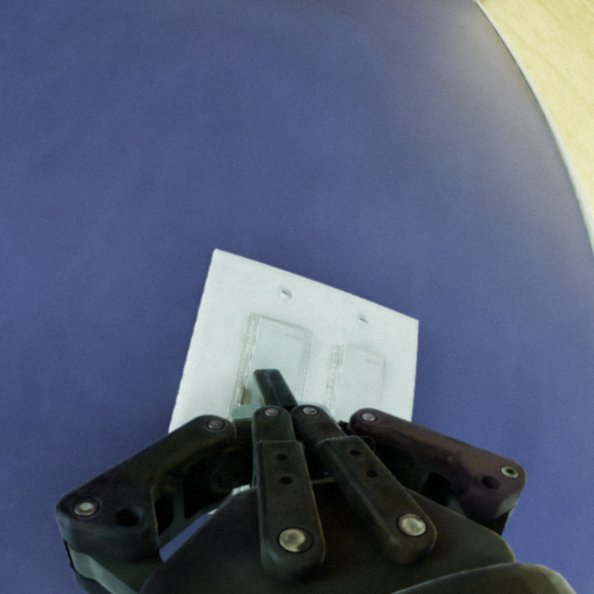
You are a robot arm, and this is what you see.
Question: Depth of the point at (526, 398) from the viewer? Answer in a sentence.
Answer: Its depth is about 281 millimeters.

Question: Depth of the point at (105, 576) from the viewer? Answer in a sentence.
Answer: Its depth is about 61 millimeters.

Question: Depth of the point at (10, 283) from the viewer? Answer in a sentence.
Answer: Its depth is about 153 millimeters.

